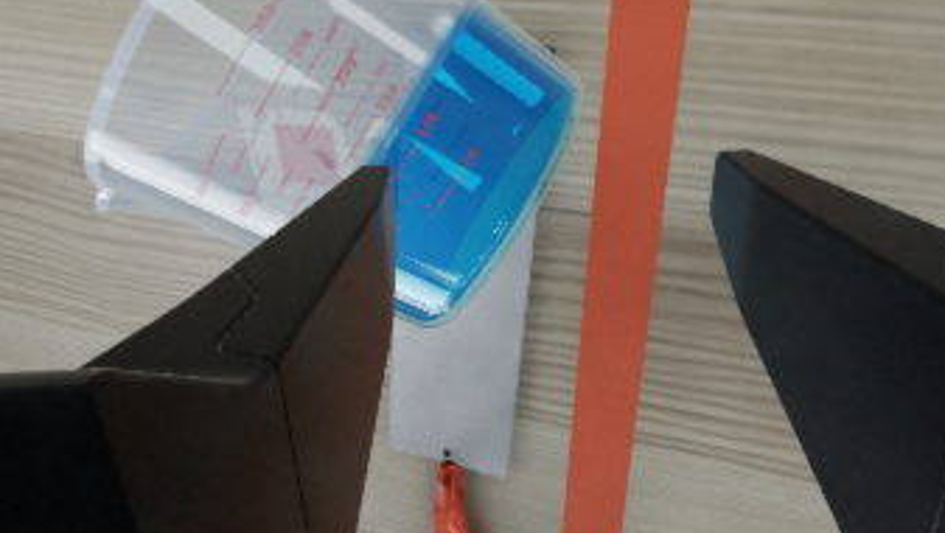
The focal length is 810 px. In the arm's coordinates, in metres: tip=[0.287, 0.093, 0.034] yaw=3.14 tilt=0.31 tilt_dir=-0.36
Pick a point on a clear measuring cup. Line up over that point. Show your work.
Clear measuring cup: at (309, 68)
Spot straight below the gripper: (628, 21)
Offset right in the picture ≈ -0.053 m
Offset up in the picture ≈ 0.007 m (as if seen from straight overhead; perspective puts the point's pixel below the landing spot)
Picture right, in the arm's axes = (cos(yaw), sin(yaw)) = (cos(3.14), sin(3.14)) = (-1.000, 0.002)
Picture up, in the arm's axes = (-sin(yaw), cos(yaw)) = (-0.002, -1.000)
Move = offset right × picture right + offset up × picture up = -0.053 × (-1.000, 0.002) + 0.007 × (-0.002, -1.000) = (0.053, -0.007) m
Target = tip + move = (0.287, 0.093) + (0.053, -0.007) = (0.340, 0.086) m
Length of the move = √(0.053² + (-0.007)²) = 0.053 m
Lined up before the move (within 0.02 m)? 0.053 ≥ 0.02, so no
